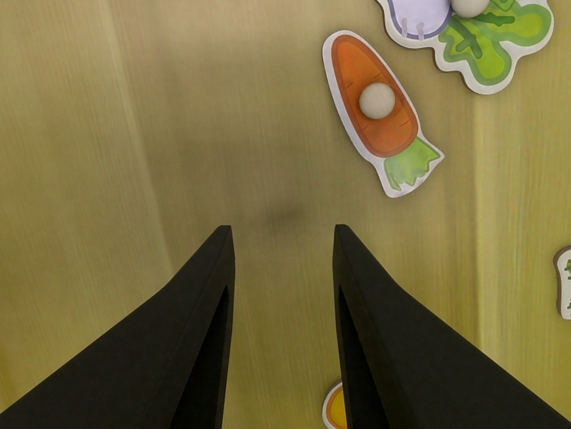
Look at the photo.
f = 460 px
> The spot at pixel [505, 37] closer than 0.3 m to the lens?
yes
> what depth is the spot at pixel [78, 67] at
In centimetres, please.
18.8 cm
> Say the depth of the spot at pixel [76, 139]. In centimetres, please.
19.7 cm
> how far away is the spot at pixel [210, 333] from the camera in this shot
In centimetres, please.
10.4 cm
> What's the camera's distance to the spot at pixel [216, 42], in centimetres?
18.5 cm
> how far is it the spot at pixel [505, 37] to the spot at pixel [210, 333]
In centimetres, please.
15.9 cm
